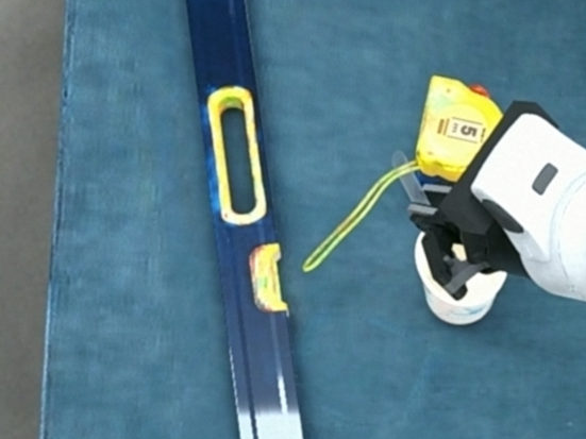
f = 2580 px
- What's the depth to point column 530, row 120?
[A] 328 centimetres
[B] 166 centimetres
[C] 233 centimetres
- [B] 166 centimetres
- How far is point column 497, row 115 from where the picture was taken?
[A] 195 centimetres
[B] 104 centimetres
- [A] 195 centimetres
- In three-dimensional space, how far apart are point column 530, row 120 and point column 234, row 289?
[A] 169 centimetres
[B] 82 centimetres
[C] 40 centimetres
[D] 19 centimetres
- [C] 40 centimetres
- Point column 498, row 275 is how far from the camera?
[A] 98 centimetres
[B] 278 centimetres
[C] 138 centimetres
[D] 196 centimetres
- [D] 196 centimetres
- How far into the scene is point column 261, row 236, counting from the camera?
[A] 199 centimetres
[B] 771 centimetres
[C] 392 centimetres
- [A] 199 centimetres
- Estimate the distance between the camera and point column 228, row 185.
[A] 432 centimetres
[B] 203 centimetres
- [B] 203 centimetres
